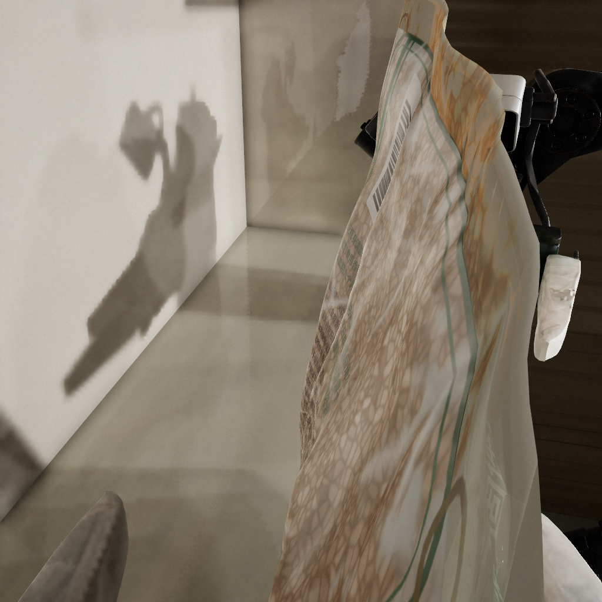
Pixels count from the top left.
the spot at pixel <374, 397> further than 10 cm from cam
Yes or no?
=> No.
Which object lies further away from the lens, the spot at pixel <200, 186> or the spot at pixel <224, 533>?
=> The spot at pixel <200, 186>.
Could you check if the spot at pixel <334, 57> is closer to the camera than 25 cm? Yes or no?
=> No.
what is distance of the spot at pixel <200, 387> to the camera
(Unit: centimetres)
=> 37.7 cm.
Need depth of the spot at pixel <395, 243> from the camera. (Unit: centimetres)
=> 10.7 cm.
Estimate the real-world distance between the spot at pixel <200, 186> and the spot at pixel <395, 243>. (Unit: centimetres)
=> 39.8 cm.
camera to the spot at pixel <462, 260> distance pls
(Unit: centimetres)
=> 5.8 cm.
